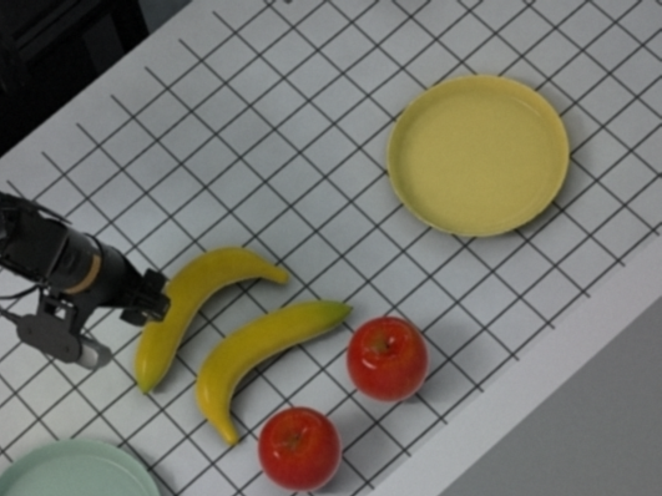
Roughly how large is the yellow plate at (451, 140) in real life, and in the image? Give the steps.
Actual size ≈ 18.0 cm
Edges: (417, 216), (539, 94)
Size in the image = √((539 - 417)² + (216 - 94)²) = 173 px
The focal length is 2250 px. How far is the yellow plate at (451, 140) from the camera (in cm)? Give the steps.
Distance = focal length · actual size / size in the image = 2250 · 18.0 / 173 = 234.1 cm
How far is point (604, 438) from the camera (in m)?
1.484
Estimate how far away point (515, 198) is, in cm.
227.6
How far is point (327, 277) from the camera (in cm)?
227.2
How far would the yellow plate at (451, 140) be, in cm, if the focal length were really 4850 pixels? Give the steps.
Distance = focal length · actual size / size in the image = 4850 · 18.0 / 173 = 504.6 cm
